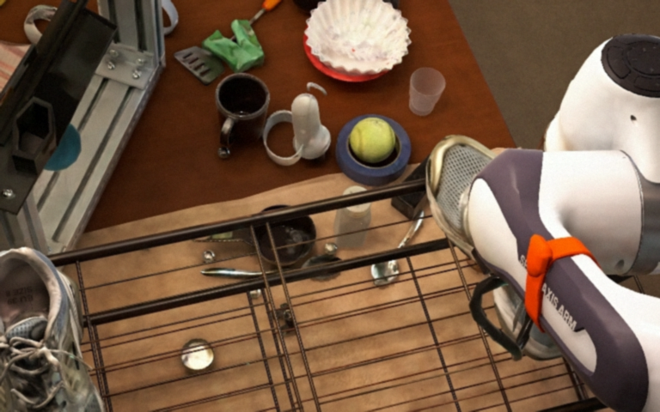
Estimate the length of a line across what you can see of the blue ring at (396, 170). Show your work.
Real size ≈ 10.7 cm
Opposite edges: (337, 141), (408, 159)
Size in the image = √((408 − 337)² + (159 − 141)²) = 73 px
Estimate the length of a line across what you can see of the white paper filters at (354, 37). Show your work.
Real size ≈ 14.9 cm
Opposite edges: (308, 37), (408, 37)
Size in the image = 408 − 308 = 100 px
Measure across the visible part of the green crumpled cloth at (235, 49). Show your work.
Real size ≈ 6.4 cm
Opposite edges: (219, 58), (256, 38)
Size in the image = √((256 − 219)² + (58 − 38)²) = 42 px
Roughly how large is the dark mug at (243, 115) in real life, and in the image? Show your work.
Real size ≈ 10.8 cm
Opposite edges: (240, 73), (246, 145)
Size in the image = √((246 − 240)² + (145 − 73)²) = 72 px
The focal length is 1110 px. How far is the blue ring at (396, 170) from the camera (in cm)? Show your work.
Distance = focal length × real size ÷ size in the image = 1110 × 10.7 ÷ 73 = 162.7 cm
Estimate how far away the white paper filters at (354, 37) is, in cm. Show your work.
Distance = focal length × real size ÷ size in the image = 1110 × 14.9 ÷ 100 = 165.4 cm
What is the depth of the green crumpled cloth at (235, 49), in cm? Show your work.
Distance = focal length × real size ÷ size in the image = 1110 × 6.4 ÷ 42 = 169.1 cm
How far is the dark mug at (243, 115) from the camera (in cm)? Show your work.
Distance = focal length × real size ÷ size in the image = 1110 × 10.8 ÷ 72 = 166.5 cm
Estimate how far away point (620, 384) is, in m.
0.672
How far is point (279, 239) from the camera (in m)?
1.552
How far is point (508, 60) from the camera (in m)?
2.710
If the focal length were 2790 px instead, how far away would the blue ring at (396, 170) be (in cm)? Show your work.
Distance = focal length × real size ÷ size in the image = 2790 × 10.7 ÷ 73 = 408.9 cm
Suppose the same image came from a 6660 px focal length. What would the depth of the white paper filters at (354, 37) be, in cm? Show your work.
Distance = focal length × real size ÷ size in the image = 6660 × 14.9 ÷ 100 = 992.3 cm
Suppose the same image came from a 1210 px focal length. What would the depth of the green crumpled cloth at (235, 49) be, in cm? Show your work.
Distance = focal length × real size ÷ size in the image = 1210 × 6.4 ÷ 42 = 184.4 cm
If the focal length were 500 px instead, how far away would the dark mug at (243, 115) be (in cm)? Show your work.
Distance = focal length × real size ÷ size in the image = 500 × 10.8 ÷ 72 = 75.0 cm
